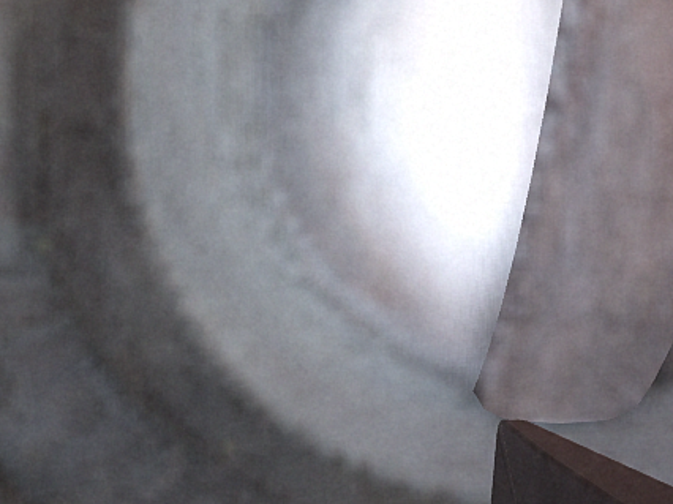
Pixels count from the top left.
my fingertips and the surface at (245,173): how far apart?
63 millimetres.
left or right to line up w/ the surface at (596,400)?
Right.
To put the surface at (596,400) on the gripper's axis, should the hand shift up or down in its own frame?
Down.
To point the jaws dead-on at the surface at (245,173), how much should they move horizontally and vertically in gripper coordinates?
3 millimetres right, 10 millimetres up.
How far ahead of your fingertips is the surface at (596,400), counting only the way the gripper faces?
66 millimetres.
